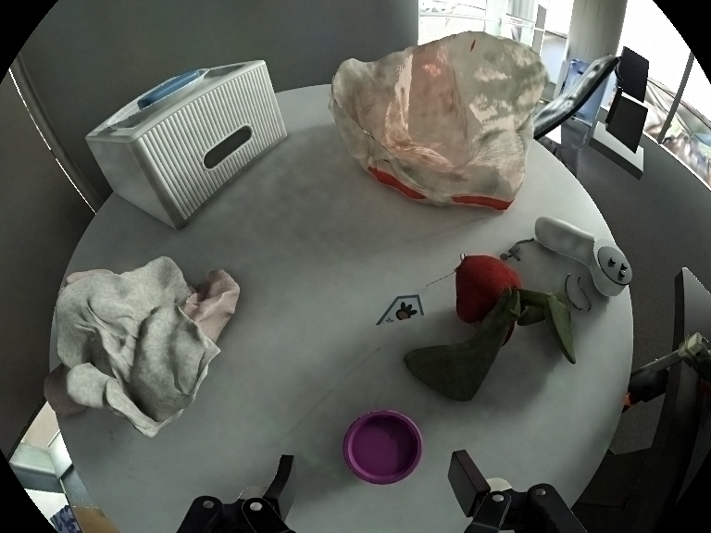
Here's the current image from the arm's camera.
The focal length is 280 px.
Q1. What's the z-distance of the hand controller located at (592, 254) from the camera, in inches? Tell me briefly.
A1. The hand controller located at (592, 254) sits 9.4 inches from the camera.

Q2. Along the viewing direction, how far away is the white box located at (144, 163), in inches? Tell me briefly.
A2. From the lens, the white box located at (144, 163) is about 10.3 inches away.

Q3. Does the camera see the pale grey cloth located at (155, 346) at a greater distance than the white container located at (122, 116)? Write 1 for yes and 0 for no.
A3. 0

